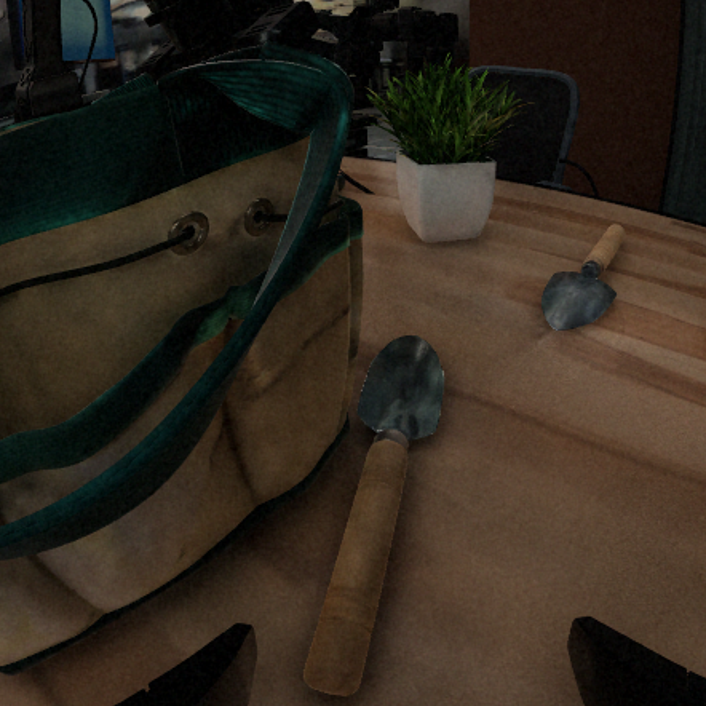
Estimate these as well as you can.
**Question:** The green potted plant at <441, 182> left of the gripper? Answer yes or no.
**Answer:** No.

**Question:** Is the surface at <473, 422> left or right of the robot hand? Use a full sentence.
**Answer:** Relative to the gripper, the surface at <473, 422> is on the right.

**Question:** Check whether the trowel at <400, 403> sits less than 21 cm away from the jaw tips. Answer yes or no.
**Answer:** Yes.

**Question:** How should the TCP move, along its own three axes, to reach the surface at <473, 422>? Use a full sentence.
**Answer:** The hand-frame displacement from the fingertips to the surface at <473, 422> is 3.3 cm to the right, 2.5 cm up and 11.6 cm forward.

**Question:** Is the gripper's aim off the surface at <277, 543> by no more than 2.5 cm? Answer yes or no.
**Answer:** No.

